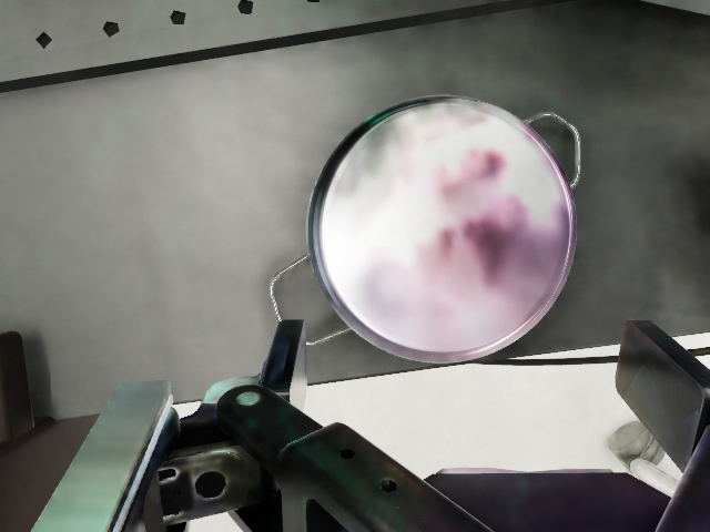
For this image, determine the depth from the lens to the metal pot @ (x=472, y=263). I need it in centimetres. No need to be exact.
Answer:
18
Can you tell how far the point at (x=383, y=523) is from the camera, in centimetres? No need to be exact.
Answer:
8
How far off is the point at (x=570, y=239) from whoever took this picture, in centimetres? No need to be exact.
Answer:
18
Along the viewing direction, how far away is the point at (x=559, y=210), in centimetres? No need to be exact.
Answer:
18
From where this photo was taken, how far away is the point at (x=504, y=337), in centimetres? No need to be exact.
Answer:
18
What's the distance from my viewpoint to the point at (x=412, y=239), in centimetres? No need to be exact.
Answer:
18
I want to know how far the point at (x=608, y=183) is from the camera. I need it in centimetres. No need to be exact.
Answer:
23
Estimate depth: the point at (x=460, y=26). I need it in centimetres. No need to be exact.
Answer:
23
